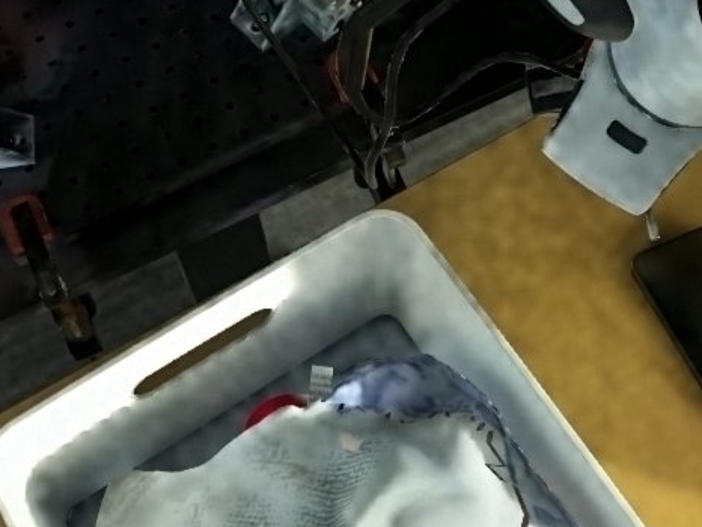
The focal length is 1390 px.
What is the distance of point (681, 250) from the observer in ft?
3.17

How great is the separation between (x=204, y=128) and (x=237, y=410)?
8.34 inches

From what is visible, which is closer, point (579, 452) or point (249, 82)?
point (579, 452)

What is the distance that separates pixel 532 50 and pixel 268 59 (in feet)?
0.65

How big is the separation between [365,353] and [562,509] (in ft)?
0.71

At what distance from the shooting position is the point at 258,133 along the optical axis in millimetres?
1013

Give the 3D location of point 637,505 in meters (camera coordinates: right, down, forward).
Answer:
(0.186, 0.157, 0.918)

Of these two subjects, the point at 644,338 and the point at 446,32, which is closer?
the point at 644,338

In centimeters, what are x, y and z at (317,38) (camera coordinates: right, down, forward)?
(-2.5, -17.0, 104.4)

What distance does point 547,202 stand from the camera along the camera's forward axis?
1007 millimetres

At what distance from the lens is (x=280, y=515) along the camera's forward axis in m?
0.80

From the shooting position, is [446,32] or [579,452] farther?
[446,32]

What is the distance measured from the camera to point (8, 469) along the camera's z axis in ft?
2.66

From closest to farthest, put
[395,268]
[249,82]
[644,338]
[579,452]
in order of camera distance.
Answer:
[579,452] → [395,268] → [644,338] → [249,82]

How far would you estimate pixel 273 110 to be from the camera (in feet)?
3.35

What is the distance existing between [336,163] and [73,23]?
9.37 inches

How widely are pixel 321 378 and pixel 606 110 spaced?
267 mm

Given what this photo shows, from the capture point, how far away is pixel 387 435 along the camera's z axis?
2.657ft

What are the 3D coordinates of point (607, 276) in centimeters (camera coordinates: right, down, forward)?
(18.0, 0.9, 98.3)

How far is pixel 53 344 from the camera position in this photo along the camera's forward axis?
70.46 inches

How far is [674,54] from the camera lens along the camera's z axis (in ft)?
1.99

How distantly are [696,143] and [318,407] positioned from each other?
0.884 ft

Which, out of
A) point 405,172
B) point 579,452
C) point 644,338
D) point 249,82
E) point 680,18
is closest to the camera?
point 680,18
